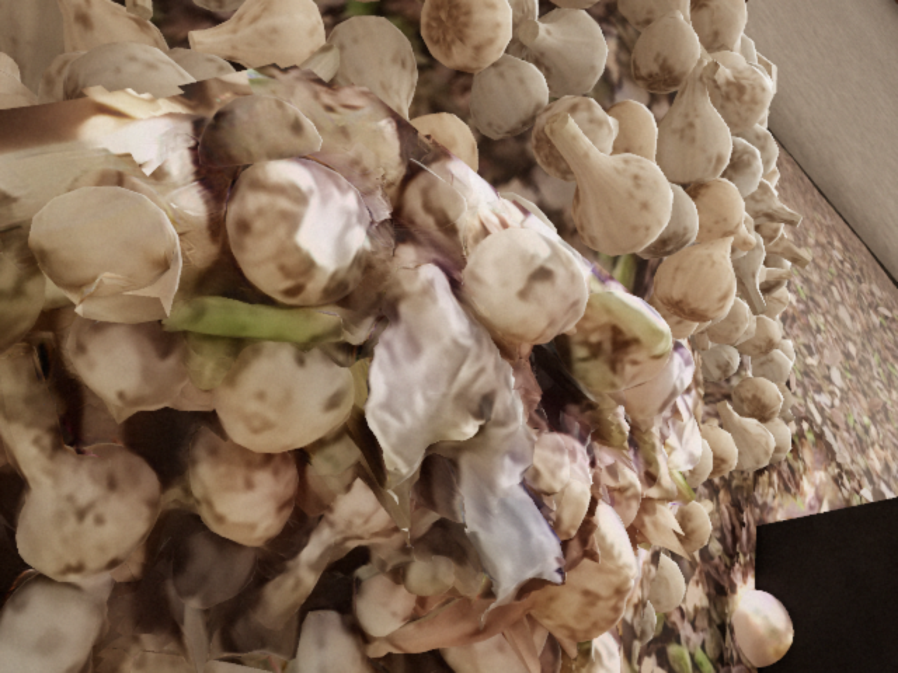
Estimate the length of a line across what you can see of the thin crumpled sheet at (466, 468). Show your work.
Physical size: about 11.6 cm
Endpoints: (394, 274), (514, 597)
Apparent size = sqrt((514 - 394)^2 + (597 - 274)^2) = 345 px
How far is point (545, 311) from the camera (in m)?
0.184
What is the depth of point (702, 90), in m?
0.342
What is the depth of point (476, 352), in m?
0.171
